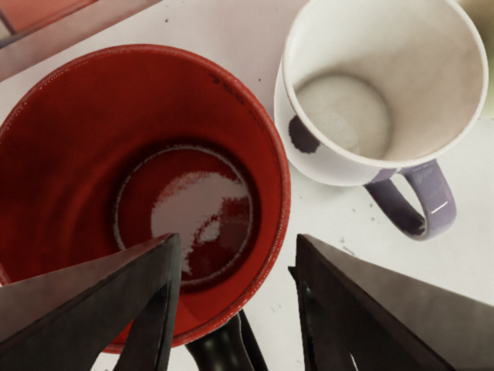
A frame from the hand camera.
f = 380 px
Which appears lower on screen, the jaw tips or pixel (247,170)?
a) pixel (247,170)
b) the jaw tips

b

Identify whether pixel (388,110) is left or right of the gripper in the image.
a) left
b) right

b

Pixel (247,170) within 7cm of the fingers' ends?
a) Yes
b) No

b

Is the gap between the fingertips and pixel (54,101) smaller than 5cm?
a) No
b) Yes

a

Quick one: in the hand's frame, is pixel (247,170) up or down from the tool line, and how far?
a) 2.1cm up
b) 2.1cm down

b

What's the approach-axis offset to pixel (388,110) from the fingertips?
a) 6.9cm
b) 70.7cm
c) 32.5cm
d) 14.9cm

d

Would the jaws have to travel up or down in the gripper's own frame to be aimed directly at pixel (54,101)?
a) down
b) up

b

